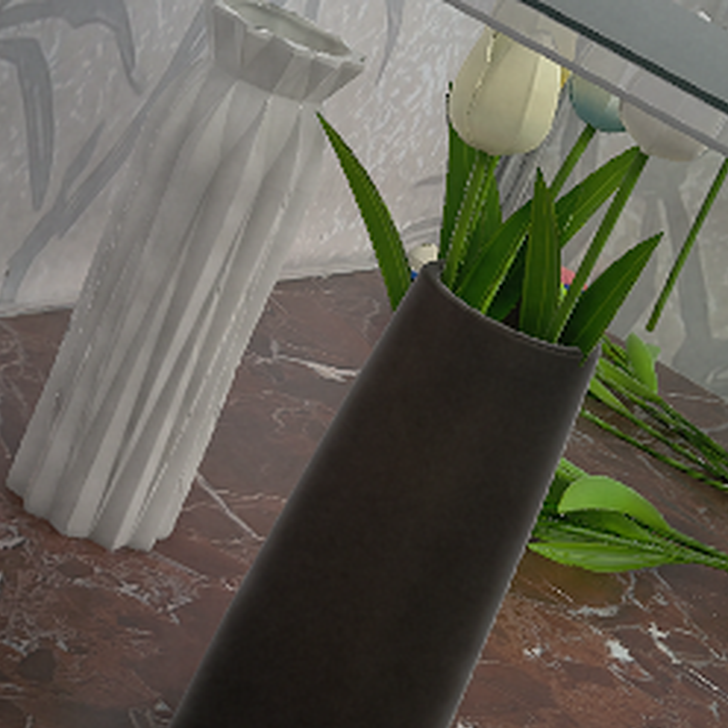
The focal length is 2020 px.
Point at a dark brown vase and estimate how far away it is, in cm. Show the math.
Location: (441, 494)
Opposite edges: (275, 520), (491, 627)
Size in pixels = √((491 - 275)² + (627 - 520)²) = 241 px
Actual size ≈ 8.6 cm
Depth = focal length × actual size / size in pixels = 2020 × 8.6 / 241 = 72.1 cm
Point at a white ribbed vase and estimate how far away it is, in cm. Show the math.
Location: (195, 289)
Opposite edges: (78, 537), (288, 12)
Size in pixels = √((288 - 78)² + (537 - 12)²) = 565 px
Actual size ≈ 24.7 cm
Depth = focal length × actual size / size in pixels = 2020 × 24.7 / 565 = 88.3 cm
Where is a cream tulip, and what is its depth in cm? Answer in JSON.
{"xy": [521, 92], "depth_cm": 65.0}
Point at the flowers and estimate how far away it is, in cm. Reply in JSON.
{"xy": [568, 518], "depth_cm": 114.9}
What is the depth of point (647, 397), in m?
1.448
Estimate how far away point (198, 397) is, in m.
0.886
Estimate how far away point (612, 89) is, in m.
0.353
